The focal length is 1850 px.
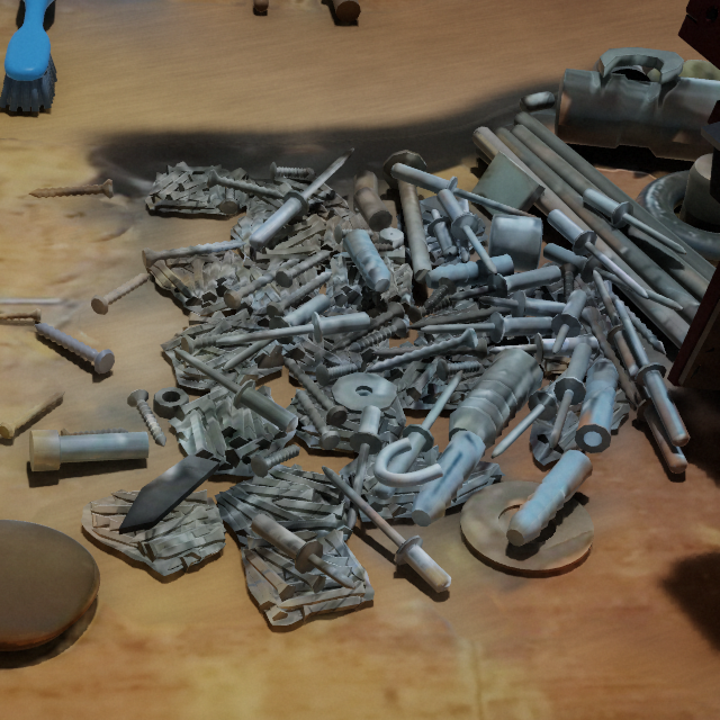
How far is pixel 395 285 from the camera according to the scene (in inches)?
21.42

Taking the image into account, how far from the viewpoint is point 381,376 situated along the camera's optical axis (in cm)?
51.8

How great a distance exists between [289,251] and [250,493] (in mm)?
110

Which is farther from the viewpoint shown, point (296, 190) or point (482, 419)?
point (296, 190)

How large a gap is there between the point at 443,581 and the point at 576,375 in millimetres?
84

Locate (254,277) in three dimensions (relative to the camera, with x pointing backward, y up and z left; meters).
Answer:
(-0.547, 0.024, 0.031)

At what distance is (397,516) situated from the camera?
0.47 m

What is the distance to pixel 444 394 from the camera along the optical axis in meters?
0.50

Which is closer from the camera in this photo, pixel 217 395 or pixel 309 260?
pixel 217 395

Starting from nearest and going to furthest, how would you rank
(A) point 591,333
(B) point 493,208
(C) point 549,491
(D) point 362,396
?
(C) point 549,491 < (D) point 362,396 < (A) point 591,333 < (B) point 493,208

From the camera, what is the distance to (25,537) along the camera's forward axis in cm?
44.6

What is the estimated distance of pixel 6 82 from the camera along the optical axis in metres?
0.63

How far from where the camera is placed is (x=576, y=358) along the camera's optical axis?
0.51 m

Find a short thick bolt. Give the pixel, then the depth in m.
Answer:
(63, 449), 0.478 m

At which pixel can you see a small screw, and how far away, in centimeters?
(60,191), 58.8 centimeters

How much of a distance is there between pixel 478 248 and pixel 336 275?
0.04 metres

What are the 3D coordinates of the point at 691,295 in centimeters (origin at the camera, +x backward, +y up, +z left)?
(-54.5, 1.9, -9.7)

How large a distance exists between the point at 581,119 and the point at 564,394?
0.499ft

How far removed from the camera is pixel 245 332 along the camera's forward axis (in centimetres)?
52.9
